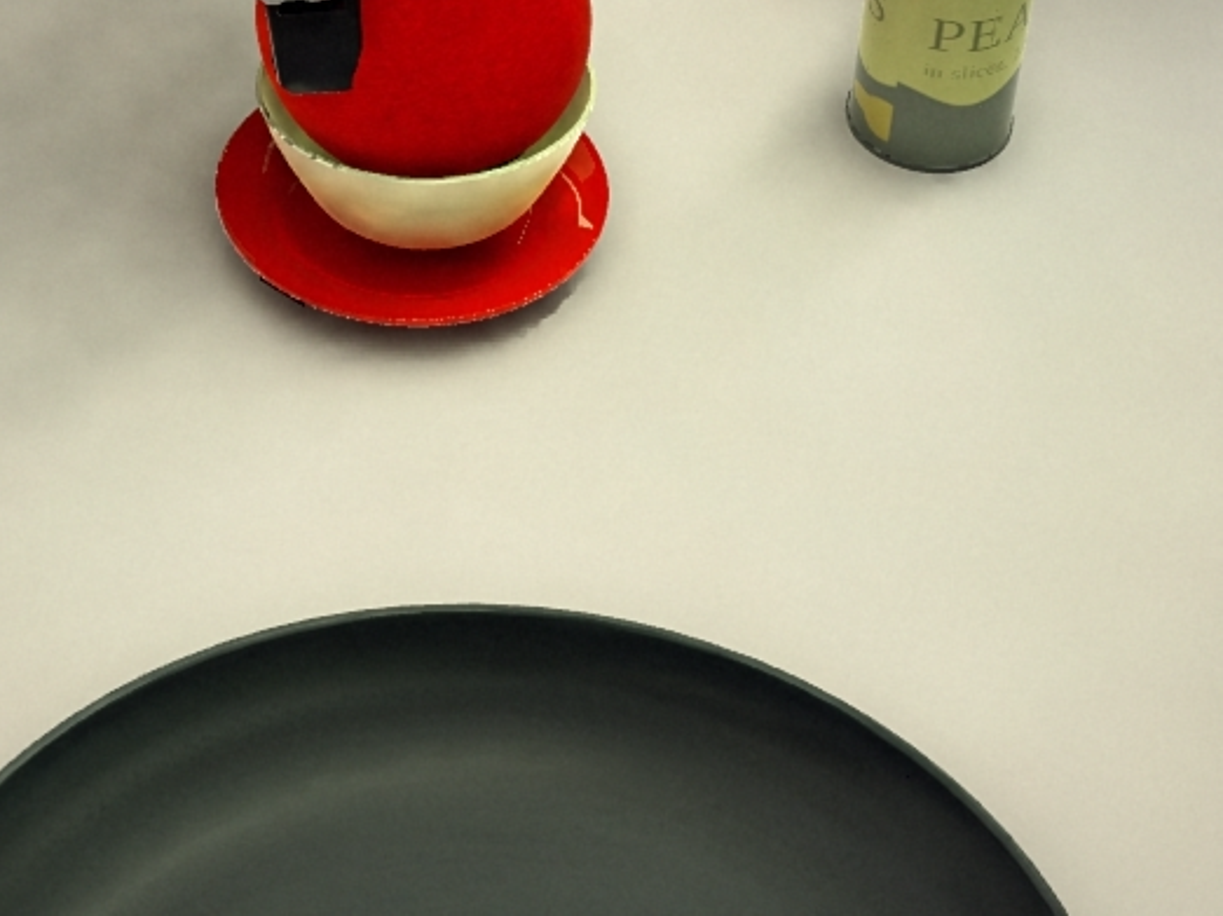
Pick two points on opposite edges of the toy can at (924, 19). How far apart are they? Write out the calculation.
Real size ≈ 4.1 cm
Endpoints: (862, 8), (1025, 38)
Size in the image = sqrt((1025 - 862)^2 + (38 - 8)^2) = 166 px
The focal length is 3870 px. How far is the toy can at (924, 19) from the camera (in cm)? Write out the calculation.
Distance = focal length * real size / size in the image = 3870 * 4.1 / 166 = 95.6 cm
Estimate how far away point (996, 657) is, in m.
0.864
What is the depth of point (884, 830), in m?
0.803
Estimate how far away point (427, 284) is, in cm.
94.0
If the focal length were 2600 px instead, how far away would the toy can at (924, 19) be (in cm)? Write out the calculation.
Distance = focal length * real size / size in the image = 2600 * 4.1 / 166 = 64.2 cm
